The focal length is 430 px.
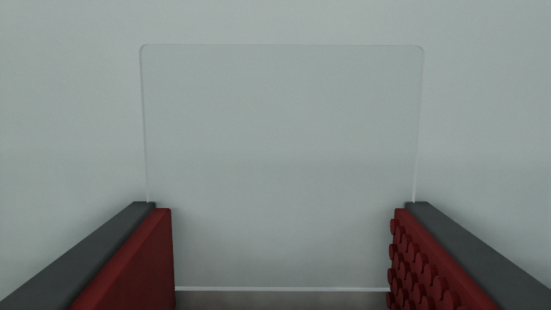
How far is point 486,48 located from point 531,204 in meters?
0.032

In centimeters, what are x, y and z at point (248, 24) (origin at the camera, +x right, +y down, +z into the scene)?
(-0.5, -2.4, 7.9)

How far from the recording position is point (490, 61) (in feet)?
0.264

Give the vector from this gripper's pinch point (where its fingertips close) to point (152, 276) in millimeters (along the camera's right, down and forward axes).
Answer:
(-21, -1, -14)

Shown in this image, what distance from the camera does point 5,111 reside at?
8.3 cm

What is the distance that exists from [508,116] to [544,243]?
1.08 inches

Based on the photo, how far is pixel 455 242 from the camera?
64 mm

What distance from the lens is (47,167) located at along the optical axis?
0.085 meters

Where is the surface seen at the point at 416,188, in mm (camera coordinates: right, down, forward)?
(28, 7, 85)

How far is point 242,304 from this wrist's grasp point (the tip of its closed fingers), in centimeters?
1.4

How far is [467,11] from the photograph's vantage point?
7.9 cm

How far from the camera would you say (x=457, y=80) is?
3.19 inches

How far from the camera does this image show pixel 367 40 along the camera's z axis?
0.080 meters

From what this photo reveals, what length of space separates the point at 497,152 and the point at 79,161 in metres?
0.081

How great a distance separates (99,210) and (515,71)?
0.276 feet

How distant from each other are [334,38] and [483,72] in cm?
2.9

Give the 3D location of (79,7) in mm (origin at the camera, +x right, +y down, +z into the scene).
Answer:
(-36, -27, 79)

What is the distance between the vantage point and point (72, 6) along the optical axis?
0.079 meters

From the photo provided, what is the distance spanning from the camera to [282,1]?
0.078 metres

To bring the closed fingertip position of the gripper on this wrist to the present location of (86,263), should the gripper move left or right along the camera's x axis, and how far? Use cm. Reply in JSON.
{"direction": "left", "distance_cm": 2.6}
